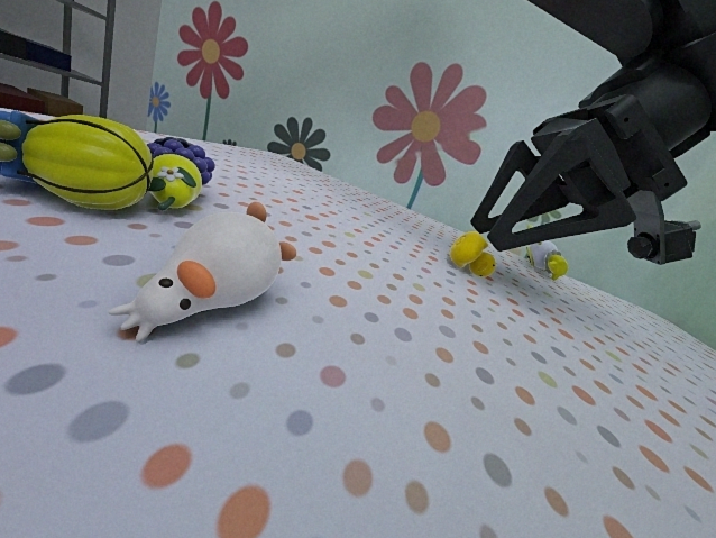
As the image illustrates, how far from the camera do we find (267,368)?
0.078 meters

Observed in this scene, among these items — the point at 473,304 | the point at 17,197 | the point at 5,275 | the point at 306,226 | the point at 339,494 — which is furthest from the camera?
the point at 306,226

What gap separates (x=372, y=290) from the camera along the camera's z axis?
13.8 cm

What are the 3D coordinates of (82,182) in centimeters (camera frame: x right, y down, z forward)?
(-9.3, -3.0, 10.6)

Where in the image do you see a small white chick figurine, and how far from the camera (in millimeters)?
(247, 254), 82 millimeters

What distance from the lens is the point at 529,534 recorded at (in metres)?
0.061

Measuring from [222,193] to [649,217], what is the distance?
30.1 centimetres

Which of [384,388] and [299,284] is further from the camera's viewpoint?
[299,284]

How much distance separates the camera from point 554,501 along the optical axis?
2.74 inches

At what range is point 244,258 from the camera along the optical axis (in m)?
0.081

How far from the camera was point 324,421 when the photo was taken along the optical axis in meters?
0.070

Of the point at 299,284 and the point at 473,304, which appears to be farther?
the point at 473,304

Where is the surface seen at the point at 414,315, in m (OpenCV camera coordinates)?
(0.026, 0.020, 0.130)

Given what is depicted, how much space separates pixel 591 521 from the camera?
0.222 ft

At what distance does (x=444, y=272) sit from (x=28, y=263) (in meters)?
0.191

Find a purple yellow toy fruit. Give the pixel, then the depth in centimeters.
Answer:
(183, 160), 14.3 centimeters

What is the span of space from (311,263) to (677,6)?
243 mm

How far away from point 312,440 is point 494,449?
49 mm

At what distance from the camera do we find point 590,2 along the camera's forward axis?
6.62 inches

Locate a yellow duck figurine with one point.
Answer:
[473, 245]
